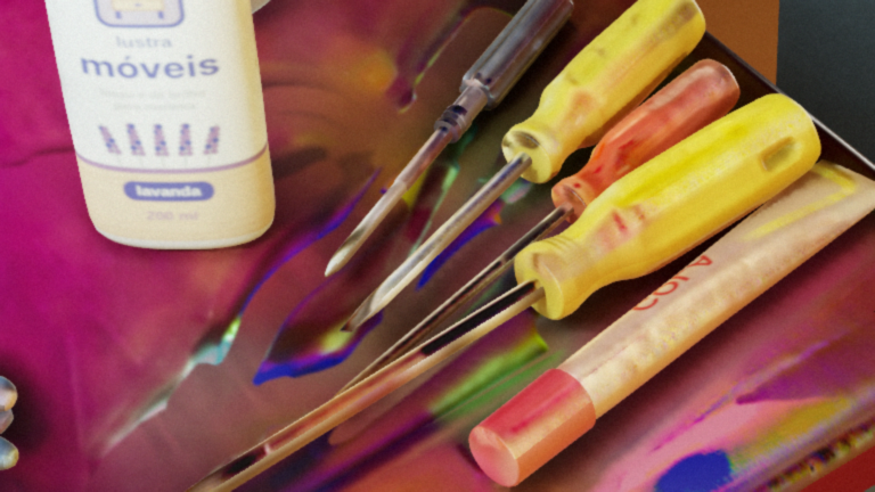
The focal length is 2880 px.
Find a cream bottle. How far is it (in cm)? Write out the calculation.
Pixel: (130, 64)
Edges: (70, 132), (264, 107)
Span in pixels = sqrt((264 - 70)^2 + (132 - 107)^2) = 196 px
True span: about 6.3 cm
Depth = focal length * true span / span in pixels = 2880 * 6.3 / 196 = 92.6 cm
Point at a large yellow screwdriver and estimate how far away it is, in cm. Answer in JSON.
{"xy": [688, 201], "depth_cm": 92.4}
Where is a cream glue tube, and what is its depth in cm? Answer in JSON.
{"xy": [784, 227], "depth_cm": 93.1}
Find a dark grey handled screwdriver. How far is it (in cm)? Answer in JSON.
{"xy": [522, 29], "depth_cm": 100.3}
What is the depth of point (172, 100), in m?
0.905
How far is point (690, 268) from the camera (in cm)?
91.7
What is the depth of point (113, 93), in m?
0.905
